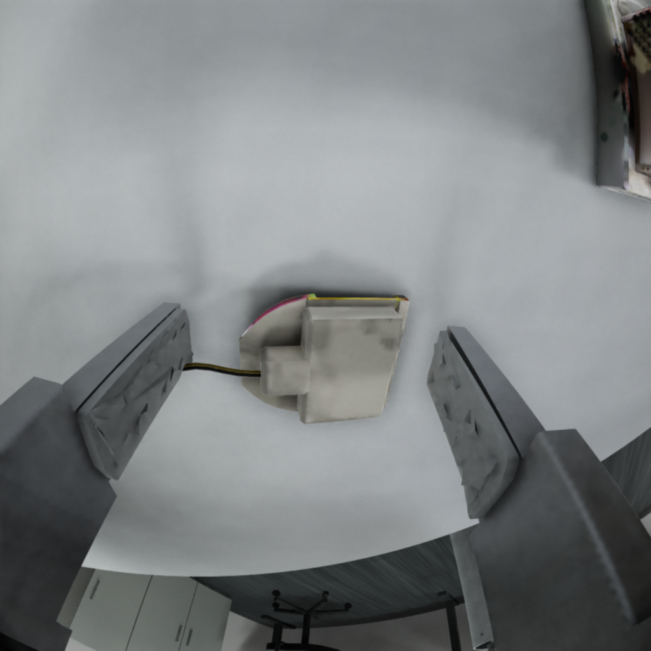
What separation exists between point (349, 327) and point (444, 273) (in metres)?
0.030

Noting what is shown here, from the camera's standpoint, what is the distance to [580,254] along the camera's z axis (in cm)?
7.6

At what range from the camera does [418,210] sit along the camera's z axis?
75 millimetres

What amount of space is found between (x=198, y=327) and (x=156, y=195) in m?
0.040

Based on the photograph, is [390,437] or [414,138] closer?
[414,138]

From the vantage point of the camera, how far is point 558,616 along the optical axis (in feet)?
0.062

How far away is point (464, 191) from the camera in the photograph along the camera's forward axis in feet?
0.236

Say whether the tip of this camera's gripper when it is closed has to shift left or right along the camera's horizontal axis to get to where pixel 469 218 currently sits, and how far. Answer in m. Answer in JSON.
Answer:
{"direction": "right", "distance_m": 0.040}

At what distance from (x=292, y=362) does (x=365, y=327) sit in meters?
0.019

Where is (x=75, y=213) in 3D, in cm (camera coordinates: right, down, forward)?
(-7.6, -3.4, 7.7)

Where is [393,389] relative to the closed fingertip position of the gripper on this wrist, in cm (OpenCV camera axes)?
(2.4, 1.4, 2.4)

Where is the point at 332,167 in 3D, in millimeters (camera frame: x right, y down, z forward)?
(2, -37, 72)

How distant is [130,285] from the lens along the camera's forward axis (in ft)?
0.285

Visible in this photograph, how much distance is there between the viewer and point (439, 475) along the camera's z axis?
0.379 ft

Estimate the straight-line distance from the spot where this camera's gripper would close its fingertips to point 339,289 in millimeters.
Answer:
19

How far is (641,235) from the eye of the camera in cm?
7.0

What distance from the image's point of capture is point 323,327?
0.073 meters

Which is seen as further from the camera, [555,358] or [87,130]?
[555,358]

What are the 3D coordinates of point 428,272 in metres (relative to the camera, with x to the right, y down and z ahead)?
(0.026, -0.014, 0.082)

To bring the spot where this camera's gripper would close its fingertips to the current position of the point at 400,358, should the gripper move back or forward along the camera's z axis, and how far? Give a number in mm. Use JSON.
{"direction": "forward", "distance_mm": 19}

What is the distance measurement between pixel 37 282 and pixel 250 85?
10.0 cm

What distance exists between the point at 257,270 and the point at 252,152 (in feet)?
0.099

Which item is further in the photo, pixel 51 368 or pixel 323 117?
pixel 51 368

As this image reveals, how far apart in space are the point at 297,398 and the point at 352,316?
2.9 cm

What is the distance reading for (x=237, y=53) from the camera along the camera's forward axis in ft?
0.194
